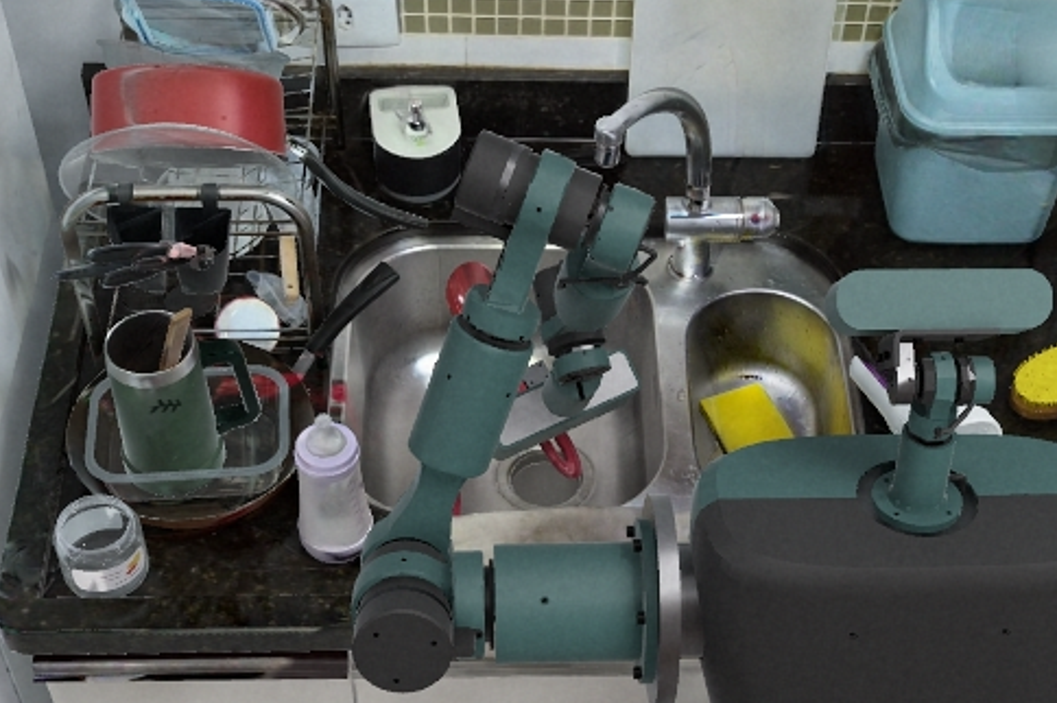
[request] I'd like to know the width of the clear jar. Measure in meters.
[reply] 0.08 metres
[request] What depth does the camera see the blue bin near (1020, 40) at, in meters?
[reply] 1.91 metres
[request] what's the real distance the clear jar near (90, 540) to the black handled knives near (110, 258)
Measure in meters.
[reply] 0.31 metres
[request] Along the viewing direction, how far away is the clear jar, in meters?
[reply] 1.73 metres
